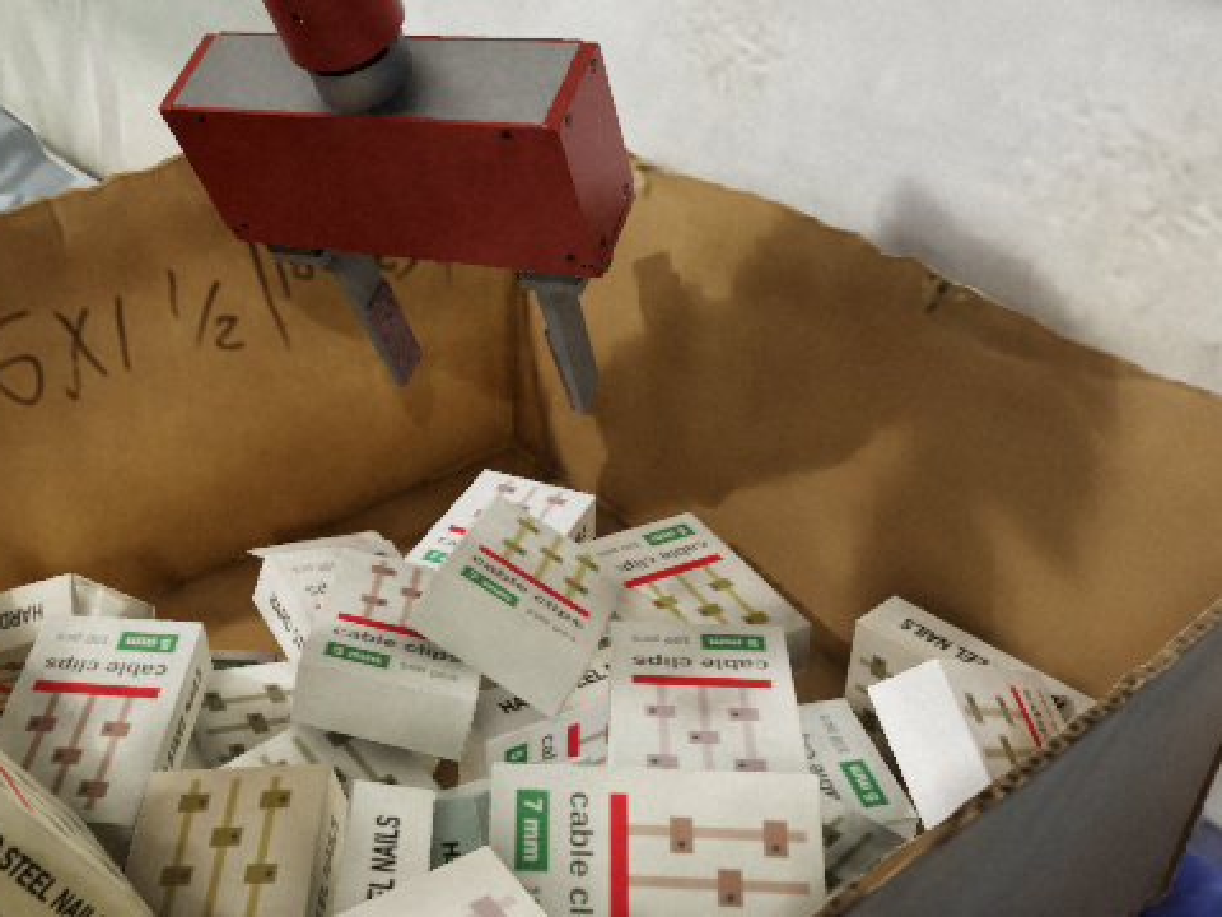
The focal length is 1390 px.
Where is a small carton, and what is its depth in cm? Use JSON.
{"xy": [385, 658], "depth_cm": 48.3}
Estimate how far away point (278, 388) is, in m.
0.681
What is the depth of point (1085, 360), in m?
0.462
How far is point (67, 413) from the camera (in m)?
0.620
